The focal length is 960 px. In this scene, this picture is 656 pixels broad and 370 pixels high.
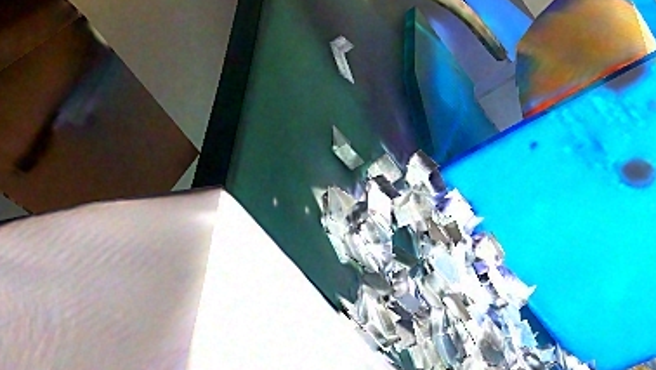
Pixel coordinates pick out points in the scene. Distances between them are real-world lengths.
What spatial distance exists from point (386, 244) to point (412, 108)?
0.850 feet

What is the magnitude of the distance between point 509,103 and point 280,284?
1.776ft

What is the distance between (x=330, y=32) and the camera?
2.485 ft

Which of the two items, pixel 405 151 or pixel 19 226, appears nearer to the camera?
pixel 19 226

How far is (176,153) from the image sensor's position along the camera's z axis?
1071 mm

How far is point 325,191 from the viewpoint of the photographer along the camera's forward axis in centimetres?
59.3

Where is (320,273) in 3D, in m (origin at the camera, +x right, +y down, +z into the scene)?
(-0.005, 0.048, 0.531)

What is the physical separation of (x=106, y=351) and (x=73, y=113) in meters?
0.603

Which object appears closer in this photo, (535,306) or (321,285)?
(321,285)

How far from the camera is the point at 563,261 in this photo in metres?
0.792

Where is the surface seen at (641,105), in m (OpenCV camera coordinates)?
(0.223, -0.058, 0.727)

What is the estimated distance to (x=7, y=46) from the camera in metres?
1.082

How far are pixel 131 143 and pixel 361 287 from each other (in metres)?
0.535

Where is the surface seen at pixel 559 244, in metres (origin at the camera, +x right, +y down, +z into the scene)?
(0.179, 0.046, 0.785)

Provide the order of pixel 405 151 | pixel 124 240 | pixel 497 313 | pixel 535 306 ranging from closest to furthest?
1. pixel 124 240
2. pixel 497 313
3. pixel 405 151
4. pixel 535 306

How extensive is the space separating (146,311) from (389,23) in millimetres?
549

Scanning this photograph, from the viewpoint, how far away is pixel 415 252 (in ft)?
2.193

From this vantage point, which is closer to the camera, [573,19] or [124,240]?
[124,240]

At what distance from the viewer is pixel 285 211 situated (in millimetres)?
534

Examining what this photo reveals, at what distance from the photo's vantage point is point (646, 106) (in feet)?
2.386

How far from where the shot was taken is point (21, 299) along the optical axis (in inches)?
18.27

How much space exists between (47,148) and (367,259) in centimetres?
46.9

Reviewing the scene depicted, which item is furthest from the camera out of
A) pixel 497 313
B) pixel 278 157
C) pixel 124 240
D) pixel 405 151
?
pixel 405 151
